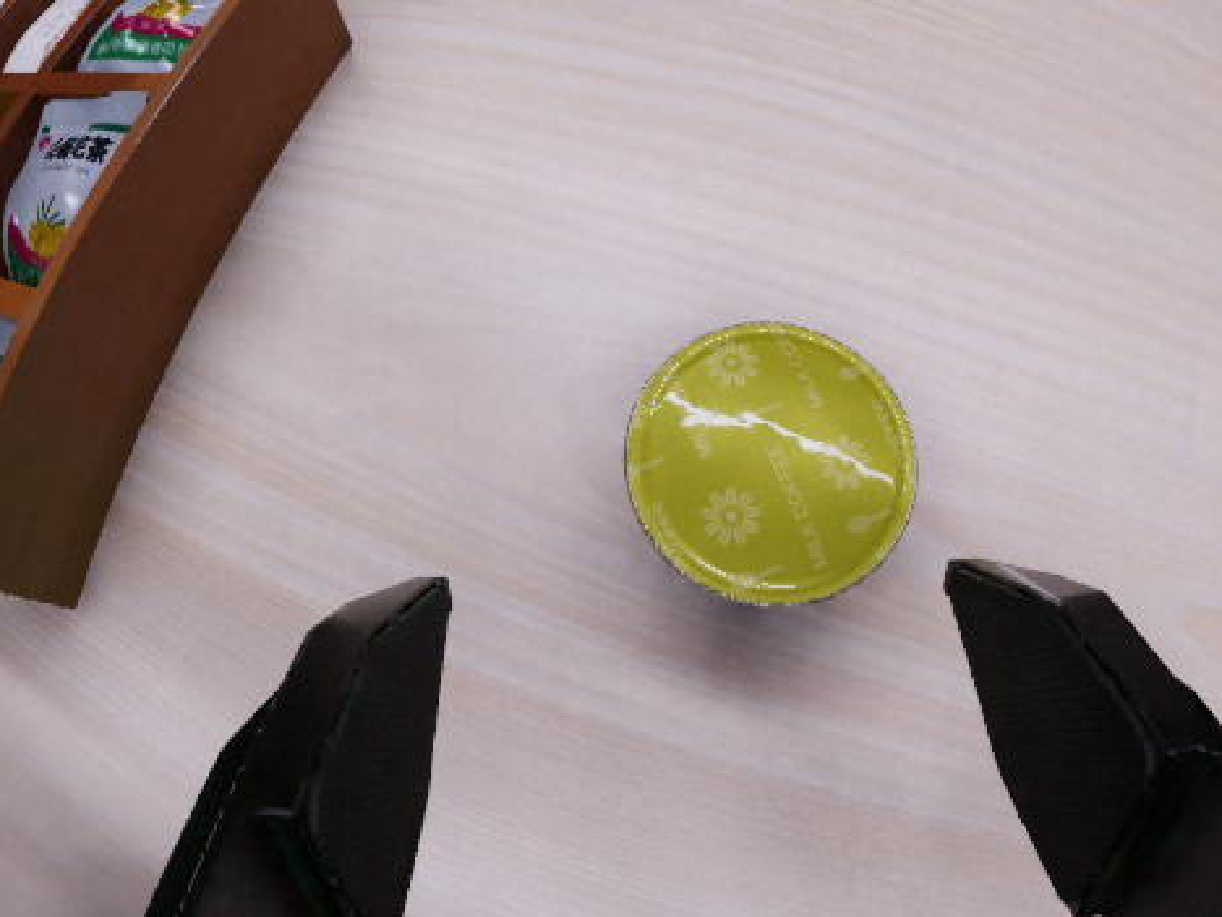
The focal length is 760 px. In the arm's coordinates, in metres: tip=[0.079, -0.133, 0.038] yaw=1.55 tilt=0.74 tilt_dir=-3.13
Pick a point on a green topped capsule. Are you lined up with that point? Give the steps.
Green topped capsule: at (735, 432)
Going straight down, the gripper lands at: (692, 623)
Error right in the picture: about 0.006 m
Error up in the picture: about 0.030 m
Picture right, in the arm's axes = (cos(yaw), sin(yaw)) = (cos(1.55), sin(1.55)) = (0.021, 1.000)
Picture up, in the arm's axes = (-sin(yaw), cos(yaw)) = (-1.000, 0.021)
Move = error right * picture right + error up * picture up = 0.006 * (0.021, 1.000) + 0.030 * (-1.000, 0.021) = (-0.030, 0.007) m
Target = tip + move = (0.079, -0.133) + (-0.030, 0.007) = (0.049, -0.126) m
Length of the move = sqrt((-0.030)^2 + 0.007^2) = 0.031 m
Lined up (within 0.02 m)? 0.031 >= 0.02, so no
